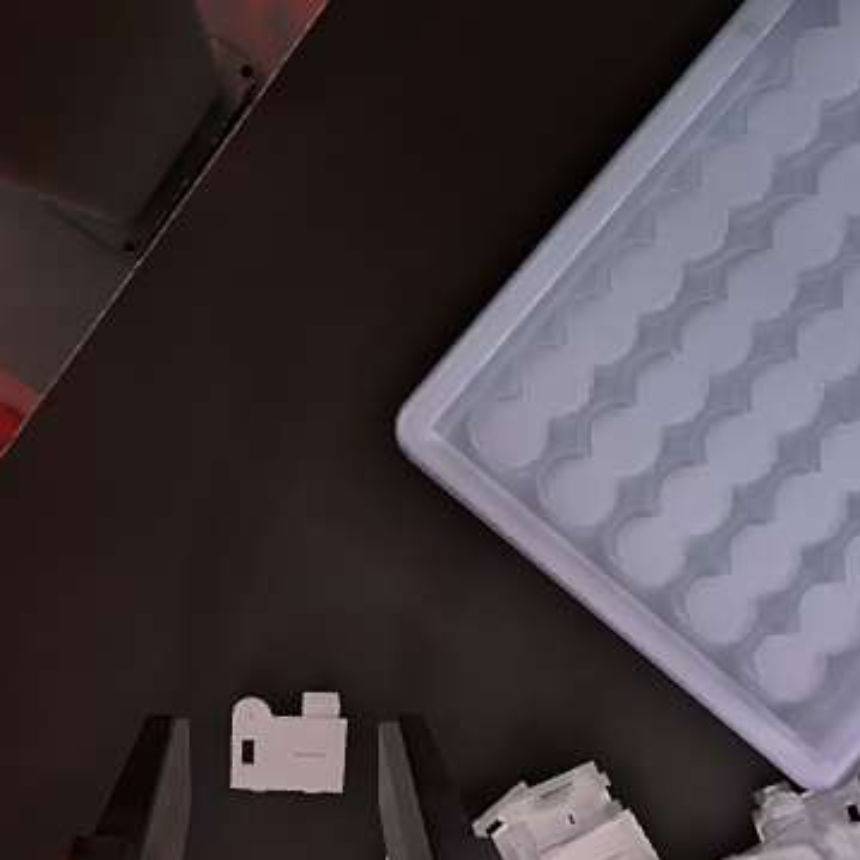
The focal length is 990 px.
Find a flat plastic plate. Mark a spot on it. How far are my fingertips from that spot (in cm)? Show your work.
Where the fingertips would meet: pixel (285, 762), depth ≈ 16.1 cm
Flat plastic plate: pixel (293, 741), depth ≈ 17.3 cm
Ahead = object depth - fingertip depth = 17.3 - 16.1 = 1.2 cm
Right of the fingertips ≈ 0.1 cm
Down from the fingertips ≈ 0.2 cm
Total distance = sqrt(ahead^2 + right^2 + down^2) = sqrt(1.2^2 + 0.1^2 + 0.2^2) = 1.2 cm
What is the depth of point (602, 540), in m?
0.172
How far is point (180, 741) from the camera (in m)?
0.151
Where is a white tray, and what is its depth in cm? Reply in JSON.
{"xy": [842, 331], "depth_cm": 16.4}
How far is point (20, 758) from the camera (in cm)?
17.7
